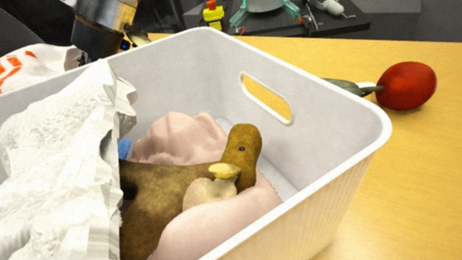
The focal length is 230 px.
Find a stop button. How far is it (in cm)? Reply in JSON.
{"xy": [212, 13], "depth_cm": 85.5}
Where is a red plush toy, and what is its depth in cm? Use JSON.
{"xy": [406, 95], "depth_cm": 33.3}
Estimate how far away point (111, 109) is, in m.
0.187
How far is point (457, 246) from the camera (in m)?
0.228
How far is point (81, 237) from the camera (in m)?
0.094
